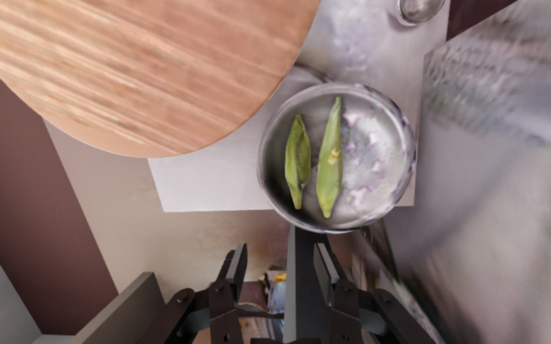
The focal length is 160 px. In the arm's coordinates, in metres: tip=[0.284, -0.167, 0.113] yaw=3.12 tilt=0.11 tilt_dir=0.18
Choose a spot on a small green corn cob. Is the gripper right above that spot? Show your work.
Small green corn cob: at (298, 173)
Going straight down, the gripper lands at: (288, 183)
Offset right in the picture: about 0.019 m
Offset up in the picture: about 0.027 m
Picture right, in the arm's axes = (cos(yaw), sin(yaw)) = (cos(3.12), sin(3.12)) = (-1.000, 0.022)
Picture up, in the arm's axes = (-sin(yaw), cos(yaw)) = (-0.022, -1.000)
Move = offset right * picture right + offset up * picture up = 0.019 * (-1.000, 0.022) + 0.027 * (-0.022, -1.000) = (-0.020, -0.027) m
Goal = tip + move = (0.284, -0.167) + (-0.020, -0.027) = (0.264, -0.194) m
Distance to move = sqrt((-0.020)^2 + (-0.027)^2) = 0.034 m
Lined up (within 0.02 m)? 0.034 >= 0.02, so no
